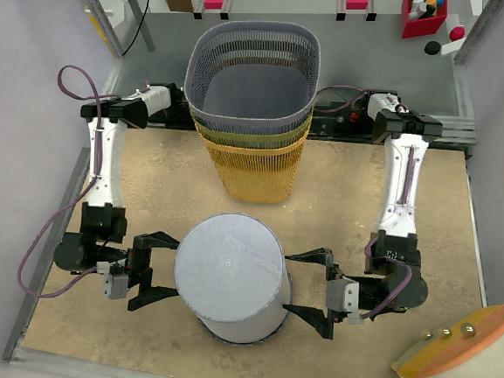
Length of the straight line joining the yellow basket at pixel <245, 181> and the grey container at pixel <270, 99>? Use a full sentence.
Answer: The distance of the yellow basket at pixel <245, 181> from the grey container at pixel <270, 99> is about 22.5cm.
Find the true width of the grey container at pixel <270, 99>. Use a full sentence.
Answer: Side to side, the width of the grey container at pixel <270, 99> is about 25.4cm.
